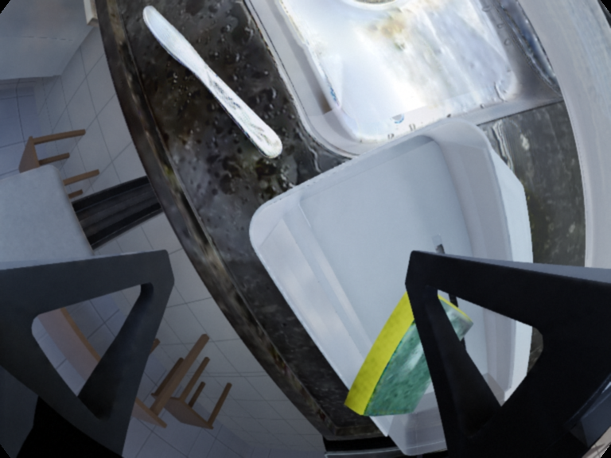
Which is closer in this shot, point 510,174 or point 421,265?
point 421,265

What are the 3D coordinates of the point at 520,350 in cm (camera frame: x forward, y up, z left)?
(13.2, -9.3, -16.4)

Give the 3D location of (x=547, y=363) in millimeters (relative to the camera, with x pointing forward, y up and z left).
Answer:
(24, -22, -40)

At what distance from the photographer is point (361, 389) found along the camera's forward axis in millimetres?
159

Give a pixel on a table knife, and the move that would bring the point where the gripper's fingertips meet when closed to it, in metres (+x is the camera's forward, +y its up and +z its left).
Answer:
(192, 62), offset (0.081, 0.153, 0.087)

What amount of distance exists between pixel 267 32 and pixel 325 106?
0.118 m

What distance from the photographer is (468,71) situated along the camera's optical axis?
227mm

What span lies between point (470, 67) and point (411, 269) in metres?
0.302

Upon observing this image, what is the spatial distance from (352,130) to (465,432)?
0.294m

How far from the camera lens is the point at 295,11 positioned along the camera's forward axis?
242 millimetres

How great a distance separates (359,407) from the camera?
152mm

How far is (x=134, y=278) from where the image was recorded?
0.064 m

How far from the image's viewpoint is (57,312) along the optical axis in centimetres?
75.8

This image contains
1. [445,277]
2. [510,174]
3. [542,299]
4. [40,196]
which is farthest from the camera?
[40,196]

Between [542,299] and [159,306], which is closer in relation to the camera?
[542,299]

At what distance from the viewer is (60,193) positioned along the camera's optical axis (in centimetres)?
22.7

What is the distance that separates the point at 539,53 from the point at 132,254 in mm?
390

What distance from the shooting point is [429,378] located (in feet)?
0.597

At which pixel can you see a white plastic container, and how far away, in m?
(268, 219), 0.154 m
